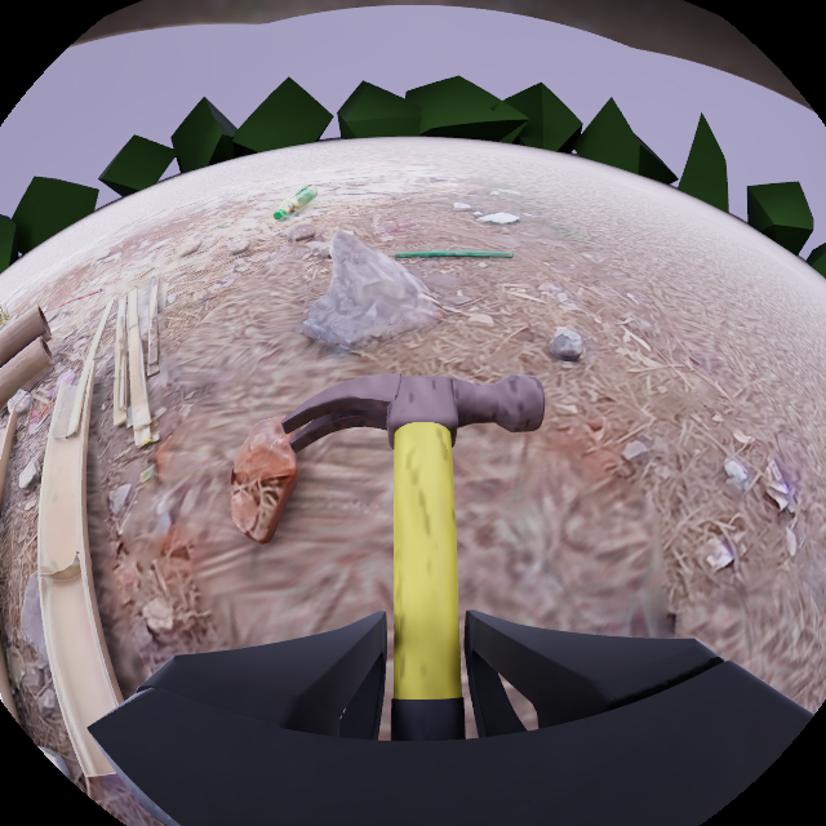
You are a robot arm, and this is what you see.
Operator: Left of the end effector or right of it, where's the pale bamboo half pole located at column 69, row 506?
Robot: Left
Operator: How far forward is the pale bamboo half pole located at column 69, row 506, measured from the fingertips along where the gripper points?
Robot: 14.3 cm
